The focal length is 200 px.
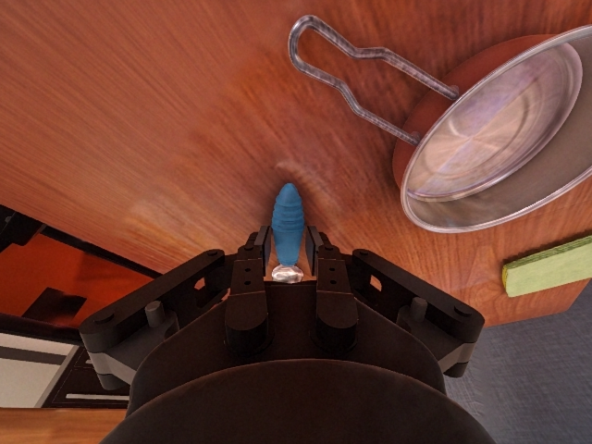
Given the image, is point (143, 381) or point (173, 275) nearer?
point (143, 381)

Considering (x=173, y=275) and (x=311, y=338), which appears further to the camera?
(x=173, y=275)

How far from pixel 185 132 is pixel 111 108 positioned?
0.112 feet

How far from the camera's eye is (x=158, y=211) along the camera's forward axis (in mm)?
149

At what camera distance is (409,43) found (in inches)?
3.49

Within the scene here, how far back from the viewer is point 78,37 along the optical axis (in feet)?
0.273

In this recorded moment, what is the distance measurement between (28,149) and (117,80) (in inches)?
2.97

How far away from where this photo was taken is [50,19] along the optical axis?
79 millimetres

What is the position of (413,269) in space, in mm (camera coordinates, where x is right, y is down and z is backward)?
(127, 52, -221)

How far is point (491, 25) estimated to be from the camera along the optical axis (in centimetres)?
8.5

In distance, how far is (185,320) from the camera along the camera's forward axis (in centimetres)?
8.9

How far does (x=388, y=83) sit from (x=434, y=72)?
0.83 inches

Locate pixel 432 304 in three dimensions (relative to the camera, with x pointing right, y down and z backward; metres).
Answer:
(0.050, 0.030, -0.074)

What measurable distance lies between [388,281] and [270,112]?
0.101 metres

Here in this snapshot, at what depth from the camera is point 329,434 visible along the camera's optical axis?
20mm

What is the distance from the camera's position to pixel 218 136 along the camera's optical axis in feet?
0.371

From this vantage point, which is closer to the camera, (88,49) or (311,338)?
(311,338)
